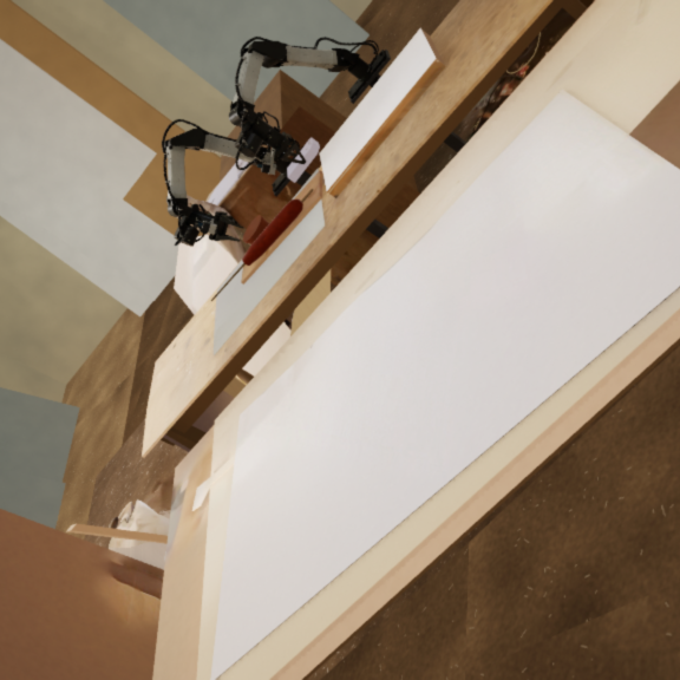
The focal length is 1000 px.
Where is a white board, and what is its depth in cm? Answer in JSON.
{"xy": [339, 154], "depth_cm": 327.4}
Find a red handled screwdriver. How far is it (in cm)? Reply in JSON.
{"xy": [265, 242], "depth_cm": 339.6}
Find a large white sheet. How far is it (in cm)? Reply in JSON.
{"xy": [475, 282], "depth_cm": 245.3}
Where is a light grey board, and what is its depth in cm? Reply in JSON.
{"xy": [273, 268], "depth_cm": 333.3}
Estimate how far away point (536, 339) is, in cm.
212.8
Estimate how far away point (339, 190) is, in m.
3.190
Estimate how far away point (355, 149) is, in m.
3.173
